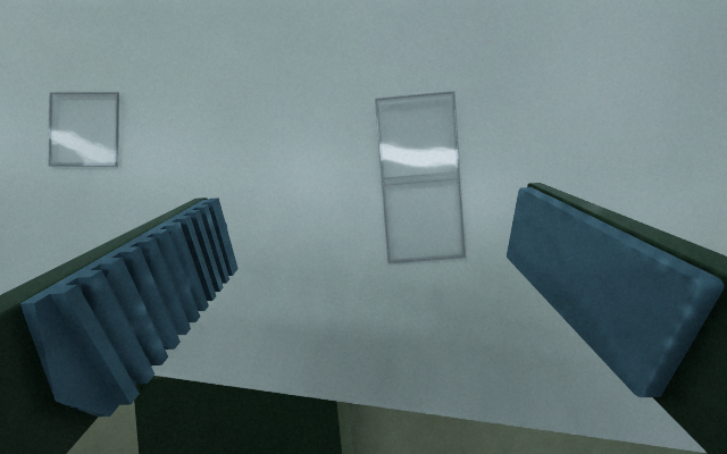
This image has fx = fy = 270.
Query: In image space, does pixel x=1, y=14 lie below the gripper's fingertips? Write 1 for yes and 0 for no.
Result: 0
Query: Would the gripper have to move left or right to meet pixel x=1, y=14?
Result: left
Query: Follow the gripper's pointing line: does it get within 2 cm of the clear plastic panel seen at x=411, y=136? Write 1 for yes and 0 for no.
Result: 0
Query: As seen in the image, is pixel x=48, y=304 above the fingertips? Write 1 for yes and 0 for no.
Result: 0
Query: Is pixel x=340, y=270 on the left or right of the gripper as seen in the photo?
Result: left
